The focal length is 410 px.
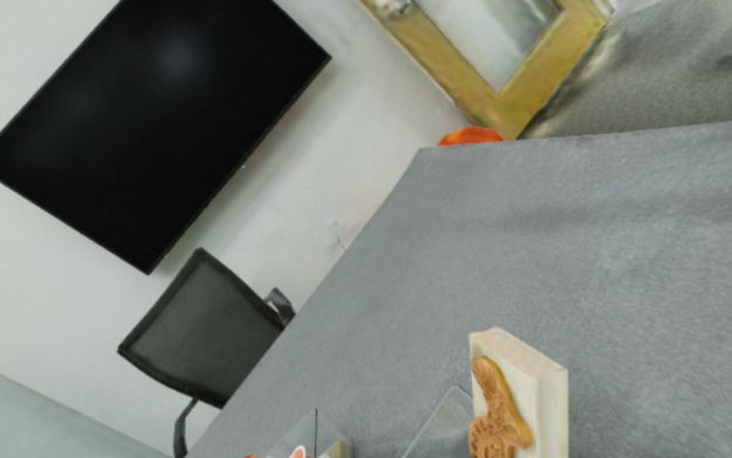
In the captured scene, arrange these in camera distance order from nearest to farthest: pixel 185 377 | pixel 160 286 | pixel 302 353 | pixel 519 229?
pixel 519 229 → pixel 302 353 → pixel 185 377 → pixel 160 286

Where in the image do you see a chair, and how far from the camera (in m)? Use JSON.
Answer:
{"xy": [199, 340], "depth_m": 1.445}

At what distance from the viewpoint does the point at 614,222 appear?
348 millimetres

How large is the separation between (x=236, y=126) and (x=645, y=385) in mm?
1744

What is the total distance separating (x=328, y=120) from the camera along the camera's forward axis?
198.3 cm

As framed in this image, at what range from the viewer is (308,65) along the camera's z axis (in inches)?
70.67

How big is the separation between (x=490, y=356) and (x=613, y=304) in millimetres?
154

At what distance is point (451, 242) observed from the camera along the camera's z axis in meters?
0.533

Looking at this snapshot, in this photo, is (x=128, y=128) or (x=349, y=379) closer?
(x=349, y=379)

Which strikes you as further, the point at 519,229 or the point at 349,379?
the point at 349,379

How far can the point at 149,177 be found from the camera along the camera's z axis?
1667 mm

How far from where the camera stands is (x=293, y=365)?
0.679 m

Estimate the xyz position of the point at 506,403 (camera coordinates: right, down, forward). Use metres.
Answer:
(0.066, 0.082, 0.189)

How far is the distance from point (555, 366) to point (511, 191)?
0.349 meters

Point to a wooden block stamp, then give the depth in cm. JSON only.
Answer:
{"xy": [502, 425], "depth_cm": 19.2}

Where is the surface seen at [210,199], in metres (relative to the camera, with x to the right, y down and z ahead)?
(-0.672, -0.126, 1.748)

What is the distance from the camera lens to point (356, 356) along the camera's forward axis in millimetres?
538

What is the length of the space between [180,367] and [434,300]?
124.9 cm

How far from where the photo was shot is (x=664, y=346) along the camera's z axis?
0.833 ft
